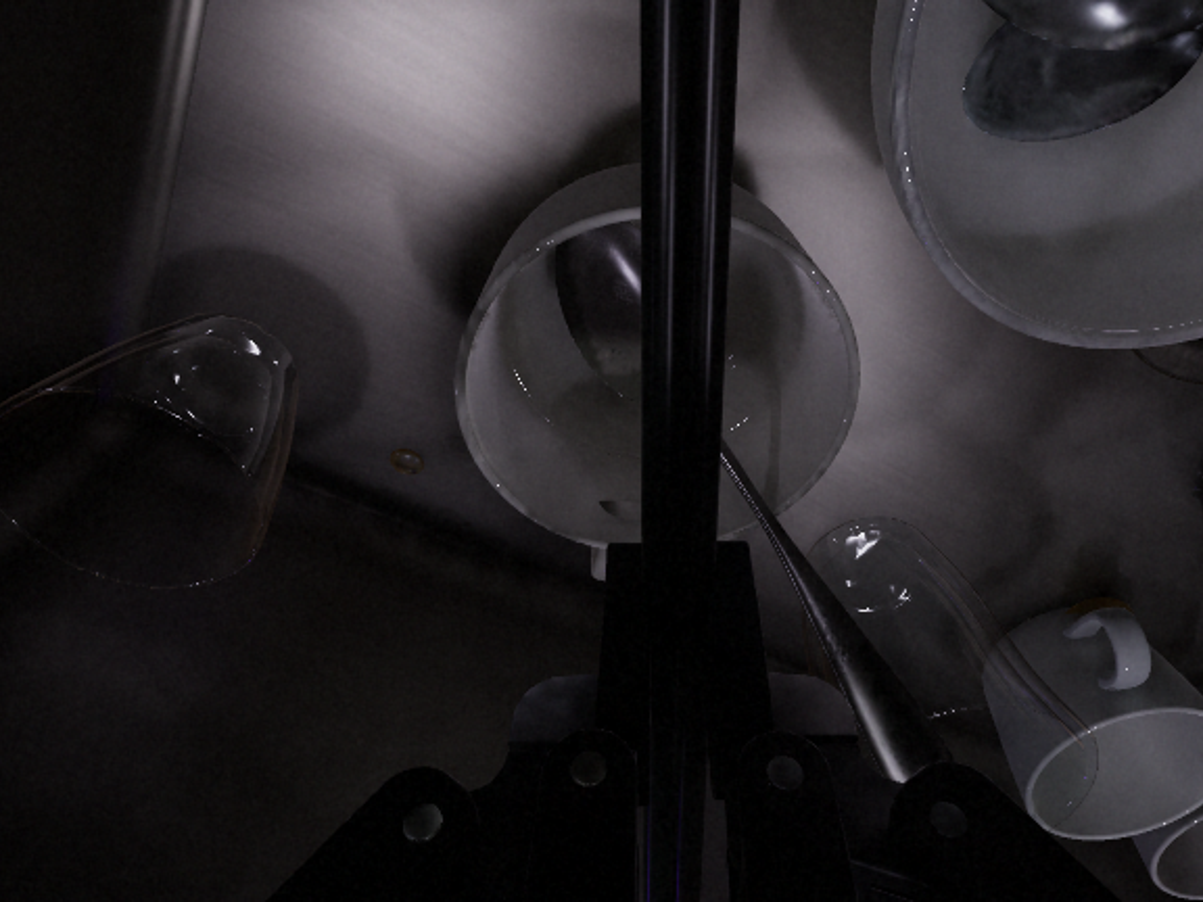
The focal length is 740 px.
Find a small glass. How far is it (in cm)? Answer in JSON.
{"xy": [205, 452], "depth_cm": 27.1}
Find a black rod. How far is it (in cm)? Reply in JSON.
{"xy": [667, 224], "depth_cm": 8.0}
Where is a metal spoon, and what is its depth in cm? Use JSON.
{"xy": [903, 729], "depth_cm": 21.4}
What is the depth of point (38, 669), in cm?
22.3
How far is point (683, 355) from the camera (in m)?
0.09
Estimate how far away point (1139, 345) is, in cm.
21.3
